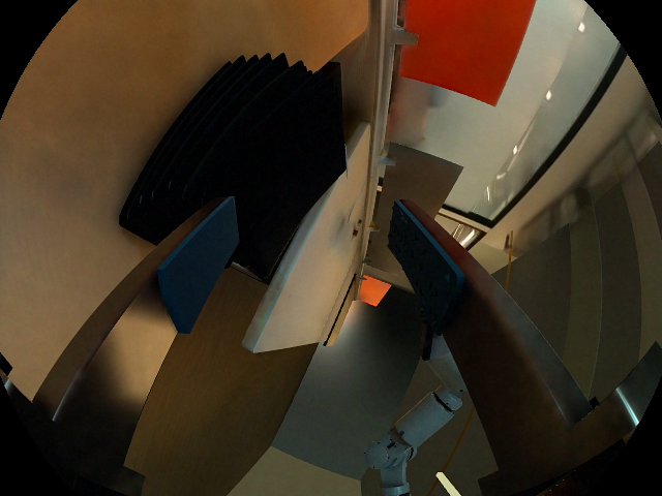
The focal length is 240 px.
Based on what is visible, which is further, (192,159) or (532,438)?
(192,159)

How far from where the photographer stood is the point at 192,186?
0.412 ft

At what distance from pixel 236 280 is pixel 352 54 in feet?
5.382

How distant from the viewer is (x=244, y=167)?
0.465 ft

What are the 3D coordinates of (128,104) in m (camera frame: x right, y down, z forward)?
(-0.145, -0.103, 0.110)

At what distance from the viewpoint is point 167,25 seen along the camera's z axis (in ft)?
0.320

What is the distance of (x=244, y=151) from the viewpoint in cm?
13.7

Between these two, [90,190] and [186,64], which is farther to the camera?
[186,64]

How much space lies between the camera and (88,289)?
0.124 meters

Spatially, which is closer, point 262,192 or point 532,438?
point 532,438

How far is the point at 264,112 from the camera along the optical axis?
154mm

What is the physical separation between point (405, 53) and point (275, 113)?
0.617 m

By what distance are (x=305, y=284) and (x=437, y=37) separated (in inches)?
30.80

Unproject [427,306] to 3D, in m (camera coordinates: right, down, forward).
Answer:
(0.026, 0.016, 0.060)

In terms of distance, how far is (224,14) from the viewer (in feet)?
0.445

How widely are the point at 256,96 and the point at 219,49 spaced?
97 mm

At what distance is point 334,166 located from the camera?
25.2 centimetres
